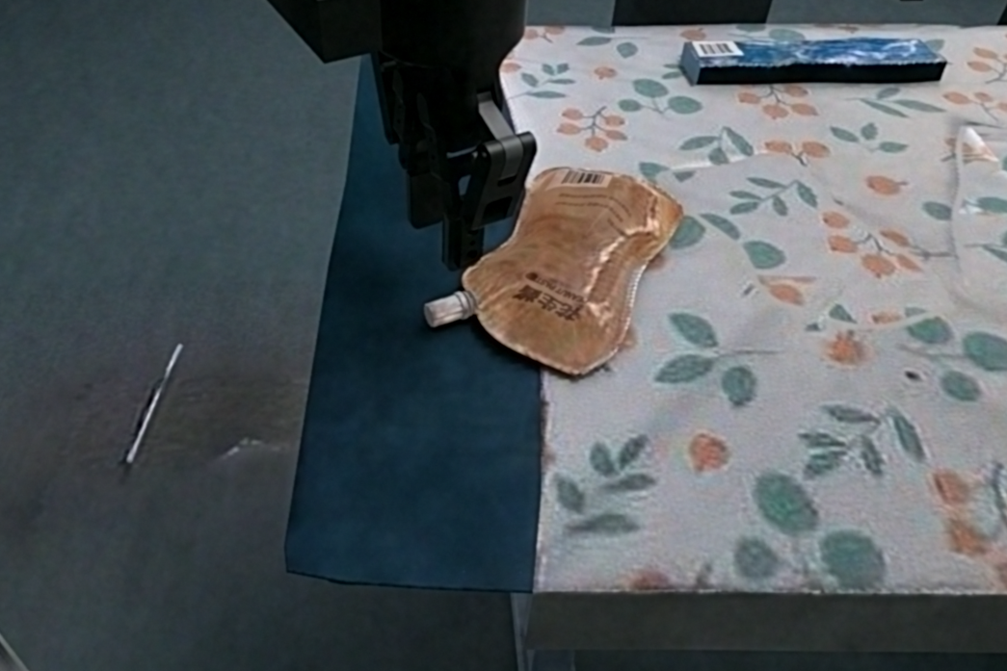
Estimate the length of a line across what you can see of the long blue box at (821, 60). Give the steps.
Physical span ~ 22.9 cm
Endpoints: (681, 61), (947, 60)
Apparent span = sqrt((947 - 681)**2 + (61 - 60)**2) = 266 px
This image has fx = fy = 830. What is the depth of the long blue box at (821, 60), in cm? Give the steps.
Distance = focal length * physical span / apparent span = 830 * 22.9 / 266 = 71.5 cm
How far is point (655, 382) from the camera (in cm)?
48.3
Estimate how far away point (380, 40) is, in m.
0.328
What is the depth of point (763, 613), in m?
0.402
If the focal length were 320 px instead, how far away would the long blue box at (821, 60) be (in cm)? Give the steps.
Distance = focal length * physical span / apparent span = 320 * 22.9 / 266 = 27.5 cm
